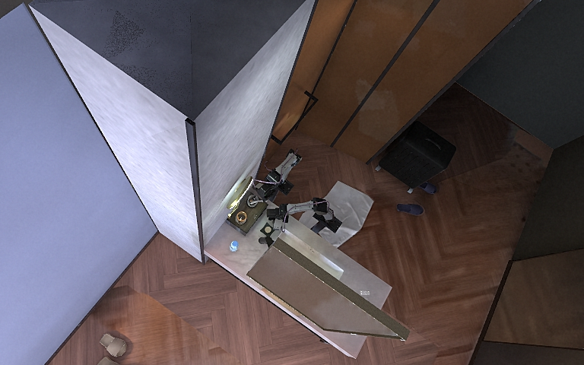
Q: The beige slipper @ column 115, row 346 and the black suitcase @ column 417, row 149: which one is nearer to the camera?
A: The beige slipper.
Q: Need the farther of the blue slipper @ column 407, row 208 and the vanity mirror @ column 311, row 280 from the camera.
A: The blue slipper.
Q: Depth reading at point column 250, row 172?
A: 229 centimetres.
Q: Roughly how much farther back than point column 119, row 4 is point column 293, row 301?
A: 125 centimetres.
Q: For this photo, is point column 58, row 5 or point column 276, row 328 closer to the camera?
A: Point column 58, row 5.
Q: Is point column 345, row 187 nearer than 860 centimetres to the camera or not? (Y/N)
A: Y.
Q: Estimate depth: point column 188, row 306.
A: 320 centimetres.
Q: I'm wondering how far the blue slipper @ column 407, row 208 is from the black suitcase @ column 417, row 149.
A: 77 centimetres.
